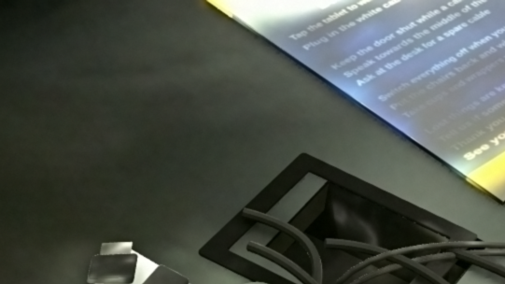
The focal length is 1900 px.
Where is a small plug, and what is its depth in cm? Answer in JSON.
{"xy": [102, 265], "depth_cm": 107.4}
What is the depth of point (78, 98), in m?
1.186
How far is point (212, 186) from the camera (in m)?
1.148
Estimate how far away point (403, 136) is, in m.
1.207
